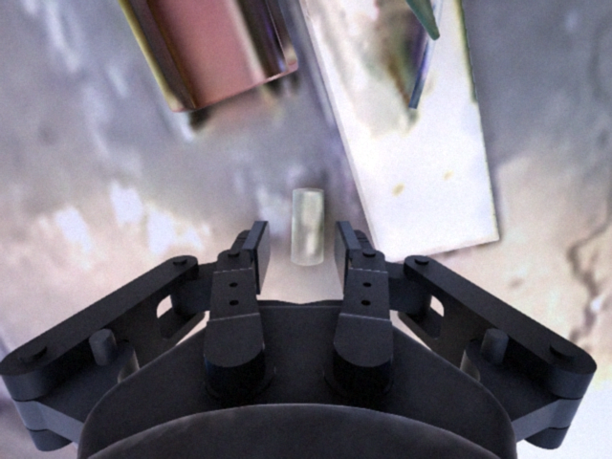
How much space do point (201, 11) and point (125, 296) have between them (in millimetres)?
120

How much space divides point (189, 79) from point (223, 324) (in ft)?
0.39

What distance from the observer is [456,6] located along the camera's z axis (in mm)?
122

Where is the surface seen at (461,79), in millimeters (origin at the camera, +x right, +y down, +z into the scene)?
(67, -65, 132)

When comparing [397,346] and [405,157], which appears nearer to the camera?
[397,346]

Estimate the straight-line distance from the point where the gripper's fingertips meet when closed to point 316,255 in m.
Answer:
0.01

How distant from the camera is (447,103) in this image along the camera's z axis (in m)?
0.14

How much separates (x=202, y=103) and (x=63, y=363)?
11.6cm

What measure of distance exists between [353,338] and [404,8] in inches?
5.10

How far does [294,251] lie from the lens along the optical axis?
163 millimetres

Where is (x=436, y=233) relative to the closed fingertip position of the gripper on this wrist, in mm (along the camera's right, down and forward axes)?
(70, -5, 1)

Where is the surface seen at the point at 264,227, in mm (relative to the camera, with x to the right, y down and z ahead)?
(-20, -1, 147)

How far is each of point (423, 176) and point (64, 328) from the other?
0.480 ft

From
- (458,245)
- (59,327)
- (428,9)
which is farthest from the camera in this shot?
(458,245)

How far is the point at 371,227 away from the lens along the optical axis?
15.8 cm

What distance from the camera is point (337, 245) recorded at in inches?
5.99

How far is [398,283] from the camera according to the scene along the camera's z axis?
0.364 ft

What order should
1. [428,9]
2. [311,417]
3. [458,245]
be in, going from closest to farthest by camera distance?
[311,417]
[428,9]
[458,245]

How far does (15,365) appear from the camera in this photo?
66 mm

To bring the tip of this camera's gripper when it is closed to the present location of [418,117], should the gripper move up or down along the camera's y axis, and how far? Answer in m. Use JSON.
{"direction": "up", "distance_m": 0.057}

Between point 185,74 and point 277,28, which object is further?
point 185,74

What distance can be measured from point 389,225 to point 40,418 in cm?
14.2

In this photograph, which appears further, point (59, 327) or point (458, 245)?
point (458, 245)

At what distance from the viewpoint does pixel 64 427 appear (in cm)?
6.6

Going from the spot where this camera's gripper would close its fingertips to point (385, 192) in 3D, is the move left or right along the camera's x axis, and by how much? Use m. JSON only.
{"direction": "right", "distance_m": 0.041}

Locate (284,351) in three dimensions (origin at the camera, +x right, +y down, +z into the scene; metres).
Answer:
(-0.005, 0.029, 0.072)

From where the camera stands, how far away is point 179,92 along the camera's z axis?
0.431ft
